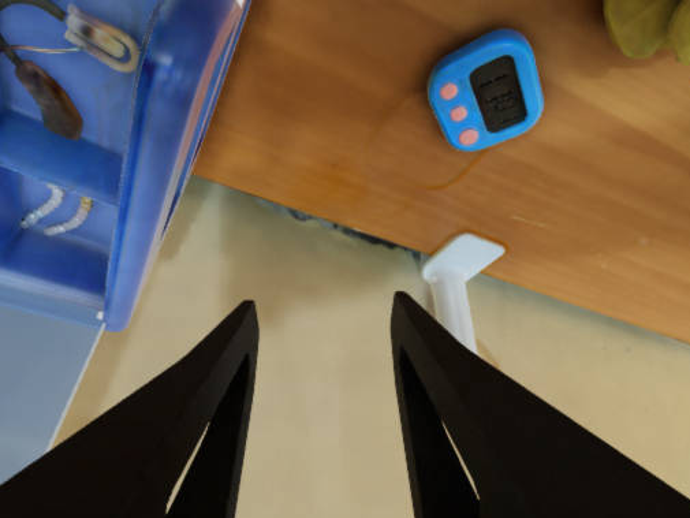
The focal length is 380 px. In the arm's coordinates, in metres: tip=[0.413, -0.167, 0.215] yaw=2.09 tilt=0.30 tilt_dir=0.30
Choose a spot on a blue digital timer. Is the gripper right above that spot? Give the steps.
Blue digital timer: pixel (476, 81)
Where the gripper would land: (348, 21)
Error right in the picture ≈ 0.079 m
Error up in the picture ≈ -0.025 m
Picture right, in the arm's axes = (cos(yaw), sin(yaw)) = (cos(2.09), sin(2.09)) = (-0.496, 0.868)
Picture up, in the arm's axes = (-sin(yaw), cos(yaw)) = (-0.868, -0.496)
Move = error right × picture right + error up × picture up = 0.079 × (-0.496, 0.868) + (-0.025) × (-0.868, -0.496) = (-0.017, 0.081) m
Target = tip + move = (0.413, -0.167) + (-0.017, 0.081) = (0.396, -0.086) m
Distance to move = √((-0.017)² + 0.081²) = 0.083 m
Lined up (within 0.02 m)? 0.083 ≥ 0.02, so no
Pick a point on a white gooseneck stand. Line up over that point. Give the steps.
White gooseneck stand: pixel (448, 298)
Where the gripper would land: (348, 21)
Error right in the picture ≈ 0.111 m
Error up in the picture ≈ -0.223 m
Picture right, in the arm's axes = (cos(yaw), sin(yaw)) = (cos(2.09), sin(2.09)) = (-0.496, 0.868)
Picture up, in the arm's axes = (-sin(yaw), cos(yaw)) = (-0.868, -0.496)
Move = error right × picture right + error up × picture up = 0.111 × (-0.496, 0.868) + (-0.223) × (-0.868, -0.496) = (0.139, 0.207) m
Target = tip + move = (0.413, -0.167) + (0.139, 0.207) = (0.552, 0.040) m
Distance to move = √(0.139² + 0.207²) = 0.249 m
Lined up before moving (within 0.02 m)? 0.249 ≥ 0.02, so no
